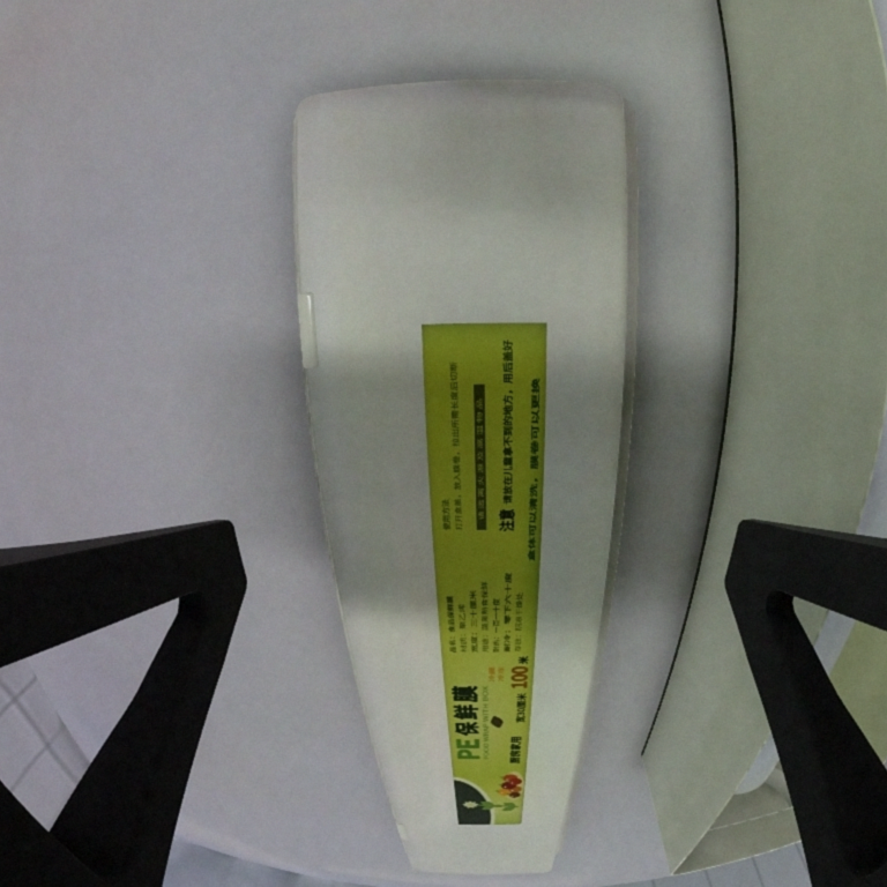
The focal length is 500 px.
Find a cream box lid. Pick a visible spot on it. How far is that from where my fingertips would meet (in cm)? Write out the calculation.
Where the fingertips would meet: pixel (487, 561), depth ~ 8.2 cm
Cream box lid: pixel (455, 647), depth ~ 14.0 cm
Forward = object depth - fingertip depth = 14.0 - 8.2 = 5.8 cm
Right of the fingertips ~ -0.9 cm
Down from the fingertips ~ 4.1 cm
Distance = sqrt(forward**2 + right**2 + down**2) = sqrt(5.8**2 + (-0.9)**2 + 4.1**2) = 7.2 cm
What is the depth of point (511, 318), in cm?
10.9
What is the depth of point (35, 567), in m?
0.035
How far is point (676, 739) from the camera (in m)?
0.163
